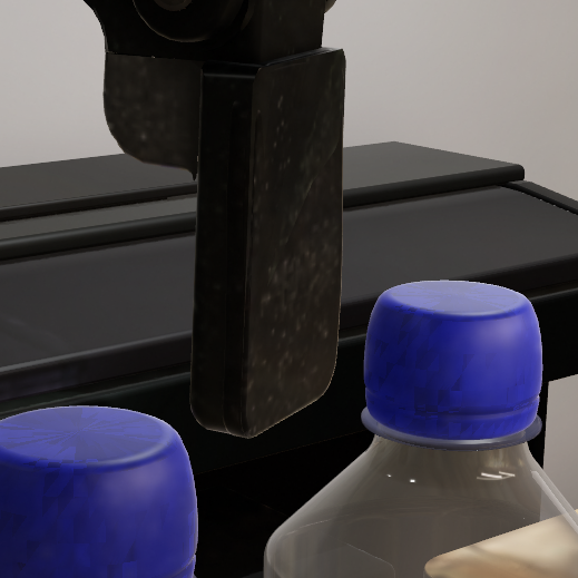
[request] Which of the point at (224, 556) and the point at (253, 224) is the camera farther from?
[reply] the point at (224, 556)
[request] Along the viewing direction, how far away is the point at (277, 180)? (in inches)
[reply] about 6.8 inches
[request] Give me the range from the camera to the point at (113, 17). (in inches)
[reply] about 6.9 inches
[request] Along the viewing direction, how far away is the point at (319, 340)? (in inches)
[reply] about 7.4 inches
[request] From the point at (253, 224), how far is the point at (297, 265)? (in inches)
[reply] about 0.5 inches
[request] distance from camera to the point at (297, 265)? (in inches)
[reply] about 7.1 inches
